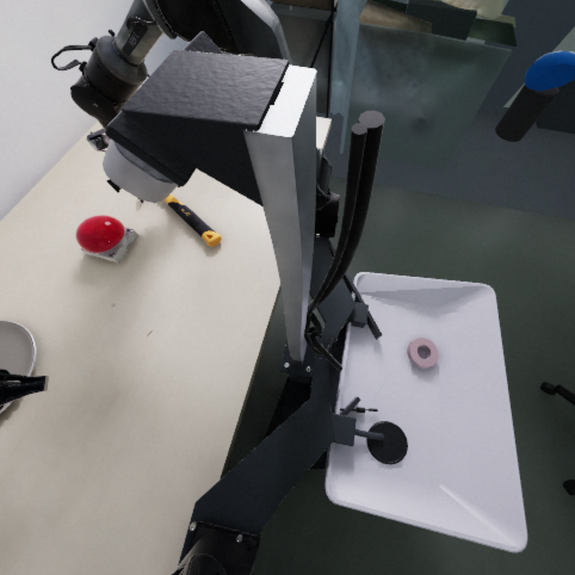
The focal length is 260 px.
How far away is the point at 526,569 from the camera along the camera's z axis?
86.5cm

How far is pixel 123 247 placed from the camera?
639mm

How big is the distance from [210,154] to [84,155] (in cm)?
94.4

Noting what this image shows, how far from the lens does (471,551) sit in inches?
35.72

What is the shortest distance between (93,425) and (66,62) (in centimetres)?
90.7

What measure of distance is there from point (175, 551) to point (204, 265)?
1.578 ft

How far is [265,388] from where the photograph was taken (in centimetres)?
121.7

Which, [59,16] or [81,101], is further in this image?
[59,16]

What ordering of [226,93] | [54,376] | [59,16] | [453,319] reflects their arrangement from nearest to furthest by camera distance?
[226,93]
[453,319]
[54,376]
[59,16]

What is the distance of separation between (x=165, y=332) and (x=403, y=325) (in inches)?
19.74

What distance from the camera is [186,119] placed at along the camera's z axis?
8.5 cm

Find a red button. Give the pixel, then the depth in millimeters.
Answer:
(91,232), 594 millimeters

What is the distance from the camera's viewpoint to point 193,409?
505mm

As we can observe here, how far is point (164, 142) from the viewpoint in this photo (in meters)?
0.10

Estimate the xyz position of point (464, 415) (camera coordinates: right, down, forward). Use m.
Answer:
(0.333, 0.233, 0.440)

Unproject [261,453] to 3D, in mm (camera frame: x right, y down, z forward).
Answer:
(-32, 266, 444)

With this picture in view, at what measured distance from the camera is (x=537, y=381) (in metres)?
1.08

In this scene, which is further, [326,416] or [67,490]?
[67,490]
